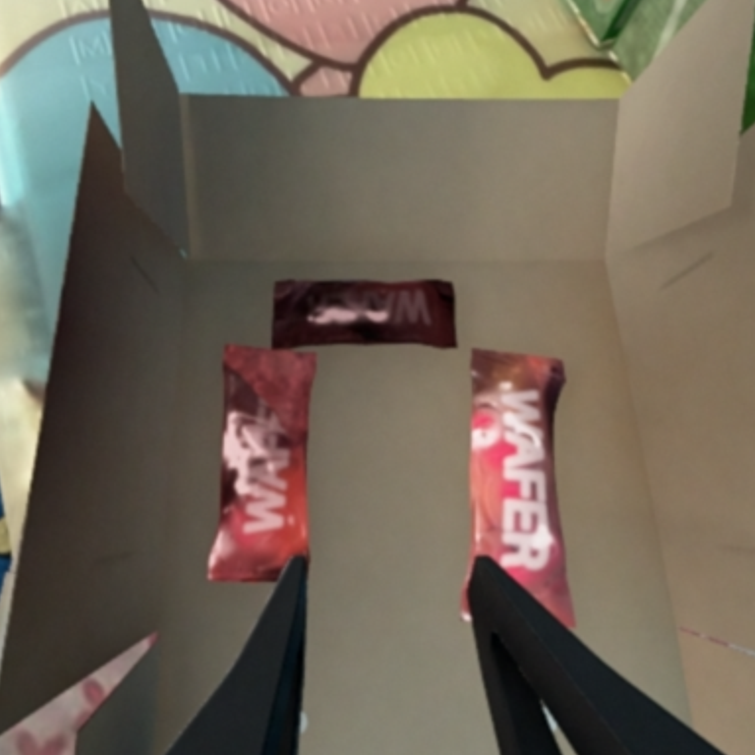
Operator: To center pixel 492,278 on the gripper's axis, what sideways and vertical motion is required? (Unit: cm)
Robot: Right by 5.9 centimetres, then up by 3.8 centimetres
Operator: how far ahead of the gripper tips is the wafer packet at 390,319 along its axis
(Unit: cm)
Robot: 9.9 centimetres
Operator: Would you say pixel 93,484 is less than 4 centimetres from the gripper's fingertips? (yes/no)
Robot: No
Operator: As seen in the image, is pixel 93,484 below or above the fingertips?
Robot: Above
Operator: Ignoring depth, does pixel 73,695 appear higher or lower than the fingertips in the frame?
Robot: Lower
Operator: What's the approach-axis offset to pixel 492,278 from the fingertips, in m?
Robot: 0.128 metres
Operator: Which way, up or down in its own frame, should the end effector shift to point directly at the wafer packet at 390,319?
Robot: Up
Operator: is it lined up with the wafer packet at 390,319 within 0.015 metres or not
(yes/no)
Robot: No
